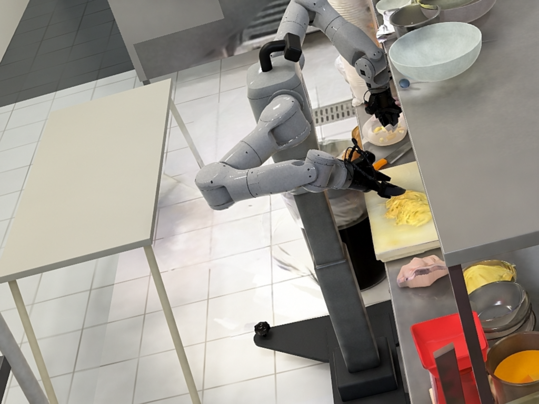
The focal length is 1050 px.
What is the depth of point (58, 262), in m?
3.700
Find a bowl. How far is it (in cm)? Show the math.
Location: (418, 56)
Edges: (392, 63), (481, 41)
Apparent span = sqrt((481 - 392)**2 + (63 - 41)**2) = 92 px
Physical span ~ 23.0 cm
Depth = focal length * physical span / apparent span = 1050 * 23.0 / 92 = 262.5 cm
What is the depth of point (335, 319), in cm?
363.9
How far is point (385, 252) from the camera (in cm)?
303.1
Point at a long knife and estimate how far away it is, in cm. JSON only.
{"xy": [381, 162], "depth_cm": 349.9}
